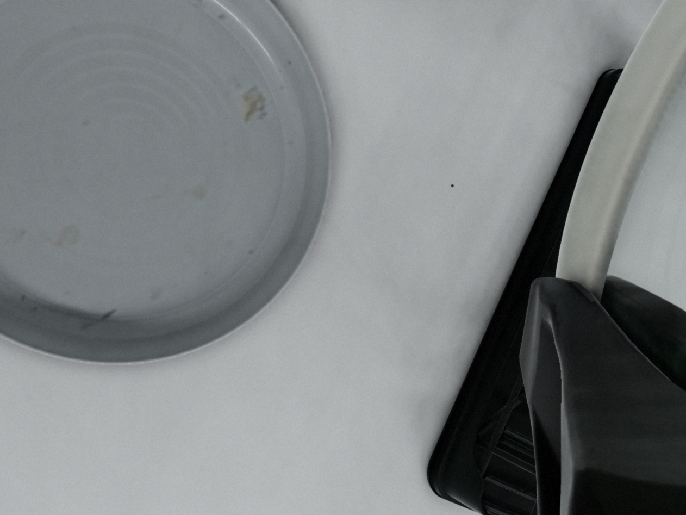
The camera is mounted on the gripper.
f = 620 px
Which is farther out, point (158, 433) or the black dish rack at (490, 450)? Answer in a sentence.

Ranking point (158, 433) and the black dish rack at (490, 450) by depth, the farther comes out as the black dish rack at (490, 450).

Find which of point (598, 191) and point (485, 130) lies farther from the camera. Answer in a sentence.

Ranking point (598, 191) and point (485, 130) by depth, the farther comes out as point (485, 130).

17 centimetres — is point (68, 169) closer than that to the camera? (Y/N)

N.

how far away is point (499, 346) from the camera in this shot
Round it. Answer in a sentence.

The distance between the lens and point (499, 346) is 37 centimetres.

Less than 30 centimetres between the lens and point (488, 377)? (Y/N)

N.

